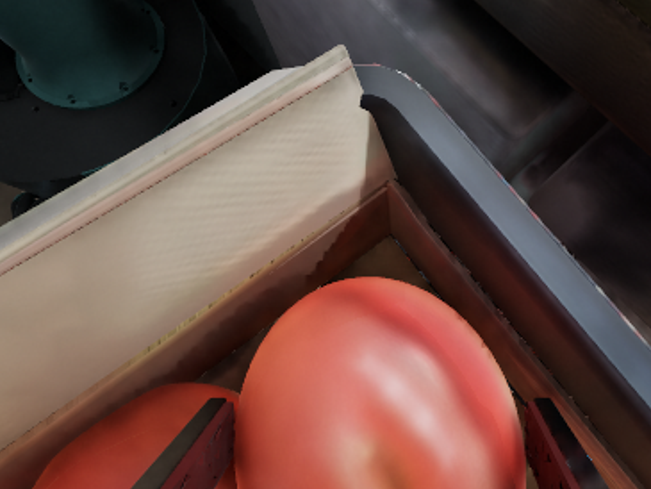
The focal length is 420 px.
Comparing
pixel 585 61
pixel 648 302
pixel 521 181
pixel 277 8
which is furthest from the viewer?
pixel 277 8

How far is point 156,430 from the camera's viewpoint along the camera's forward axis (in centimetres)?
16.4

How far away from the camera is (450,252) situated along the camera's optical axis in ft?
0.475

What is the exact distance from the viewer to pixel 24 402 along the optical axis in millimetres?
138

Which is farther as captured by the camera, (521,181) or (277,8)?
(277,8)

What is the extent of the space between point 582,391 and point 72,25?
0.796m

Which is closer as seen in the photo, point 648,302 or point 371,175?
point 371,175

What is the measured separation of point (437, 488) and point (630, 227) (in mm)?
333

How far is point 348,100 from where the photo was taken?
0.387ft

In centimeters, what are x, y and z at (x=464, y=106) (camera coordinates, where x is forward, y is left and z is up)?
(29.8, -11.0, 10.9)

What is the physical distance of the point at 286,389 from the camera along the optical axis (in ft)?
0.387

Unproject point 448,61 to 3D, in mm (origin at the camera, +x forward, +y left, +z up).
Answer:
(285, -94, 138)

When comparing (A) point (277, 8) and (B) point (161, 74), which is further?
(B) point (161, 74)

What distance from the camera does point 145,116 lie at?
781 millimetres

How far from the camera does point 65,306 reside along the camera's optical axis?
123 millimetres

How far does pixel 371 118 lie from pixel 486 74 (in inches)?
8.06

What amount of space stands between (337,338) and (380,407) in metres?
0.021

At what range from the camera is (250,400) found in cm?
12.8

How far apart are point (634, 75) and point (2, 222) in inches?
48.57

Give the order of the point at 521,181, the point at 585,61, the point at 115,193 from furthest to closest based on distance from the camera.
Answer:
the point at 521,181, the point at 585,61, the point at 115,193

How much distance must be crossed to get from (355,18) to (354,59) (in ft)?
0.255

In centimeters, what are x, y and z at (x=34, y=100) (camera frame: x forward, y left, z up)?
(81.1, 48.3, 25.9)

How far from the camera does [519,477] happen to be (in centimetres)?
11.5
